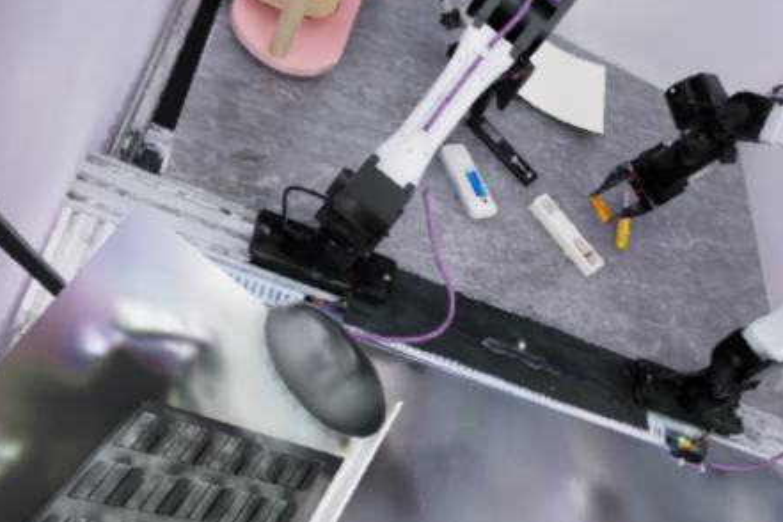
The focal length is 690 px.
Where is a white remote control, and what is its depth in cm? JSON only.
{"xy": [558, 221], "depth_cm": 111.2}
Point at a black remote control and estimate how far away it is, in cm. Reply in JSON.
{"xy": [503, 151], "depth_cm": 114.0}
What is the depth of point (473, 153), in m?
1.131
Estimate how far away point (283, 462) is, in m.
0.392
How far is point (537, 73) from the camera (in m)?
1.282
